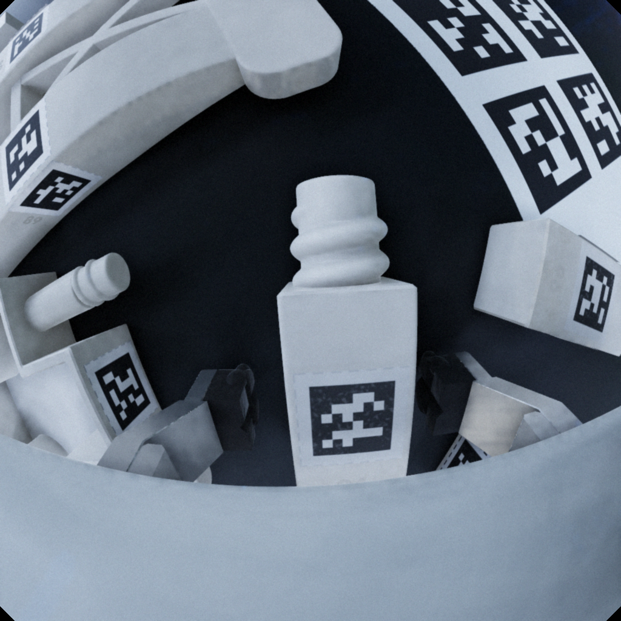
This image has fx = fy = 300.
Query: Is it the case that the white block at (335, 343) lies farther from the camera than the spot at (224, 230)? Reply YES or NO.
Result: NO.
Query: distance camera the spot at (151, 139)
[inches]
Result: Around 3.0 inches.
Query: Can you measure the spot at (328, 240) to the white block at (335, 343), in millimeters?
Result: Close to 22 millimeters.
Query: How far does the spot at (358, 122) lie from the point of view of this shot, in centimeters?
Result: Maybe 8.1 centimeters.
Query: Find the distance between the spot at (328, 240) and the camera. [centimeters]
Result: Close to 6.1 centimeters.
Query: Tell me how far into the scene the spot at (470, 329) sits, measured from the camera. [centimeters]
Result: I'd estimate 9.3 centimeters.
